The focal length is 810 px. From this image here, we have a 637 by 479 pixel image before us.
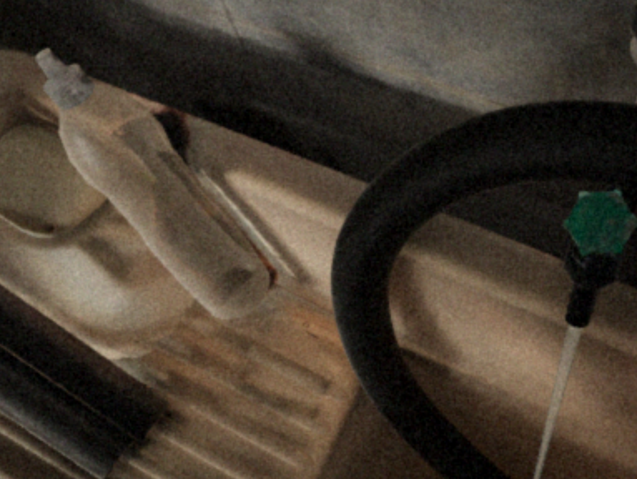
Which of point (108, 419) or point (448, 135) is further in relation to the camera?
point (108, 419)

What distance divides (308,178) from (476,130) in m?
0.180

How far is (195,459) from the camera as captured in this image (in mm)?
583

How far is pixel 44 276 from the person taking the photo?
606 millimetres

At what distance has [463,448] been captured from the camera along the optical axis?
625 millimetres

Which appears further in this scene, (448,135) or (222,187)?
(222,187)

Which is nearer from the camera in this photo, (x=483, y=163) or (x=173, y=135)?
(x=483, y=163)

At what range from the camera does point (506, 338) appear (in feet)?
1.687

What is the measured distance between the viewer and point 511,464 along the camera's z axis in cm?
69.0

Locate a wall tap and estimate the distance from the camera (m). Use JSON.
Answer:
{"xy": [587, 286], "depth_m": 0.344}

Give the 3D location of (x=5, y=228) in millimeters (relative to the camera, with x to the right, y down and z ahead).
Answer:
(-228, -8, 629)

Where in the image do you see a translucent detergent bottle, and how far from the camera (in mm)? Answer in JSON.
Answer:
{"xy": [217, 266], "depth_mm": 575}

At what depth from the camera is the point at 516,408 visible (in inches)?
23.09

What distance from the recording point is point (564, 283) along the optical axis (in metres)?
0.455

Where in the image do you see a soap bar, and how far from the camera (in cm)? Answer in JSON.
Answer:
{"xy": [24, 195], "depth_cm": 60.5}

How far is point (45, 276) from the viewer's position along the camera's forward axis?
1.986 ft

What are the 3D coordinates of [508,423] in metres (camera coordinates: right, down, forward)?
(0.147, 0.142, 0.618)

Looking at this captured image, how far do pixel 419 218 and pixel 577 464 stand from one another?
0.315 m

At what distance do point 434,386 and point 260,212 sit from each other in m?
0.200

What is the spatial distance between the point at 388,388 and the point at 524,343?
4.20 inches

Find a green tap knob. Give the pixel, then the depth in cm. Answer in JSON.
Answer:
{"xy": [591, 217], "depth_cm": 30.4}
